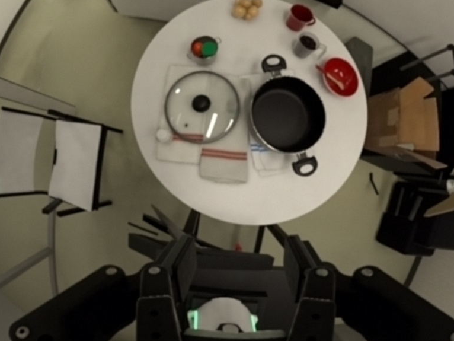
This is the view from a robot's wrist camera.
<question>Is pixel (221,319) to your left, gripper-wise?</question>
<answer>Yes.</answer>
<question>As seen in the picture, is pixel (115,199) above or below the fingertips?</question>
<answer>Above.</answer>
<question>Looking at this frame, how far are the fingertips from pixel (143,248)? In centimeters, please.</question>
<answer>43.8 centimeters.</answer>
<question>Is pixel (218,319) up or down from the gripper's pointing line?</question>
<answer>Down.</answer>
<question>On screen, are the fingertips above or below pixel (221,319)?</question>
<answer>Above.</answer>
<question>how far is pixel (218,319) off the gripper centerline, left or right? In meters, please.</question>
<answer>Left by 0.057 meters.</answer>
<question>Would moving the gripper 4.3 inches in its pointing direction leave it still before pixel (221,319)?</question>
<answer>Yes.</answer>
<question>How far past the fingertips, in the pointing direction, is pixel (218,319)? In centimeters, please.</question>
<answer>23.5 centimeters.</answer>
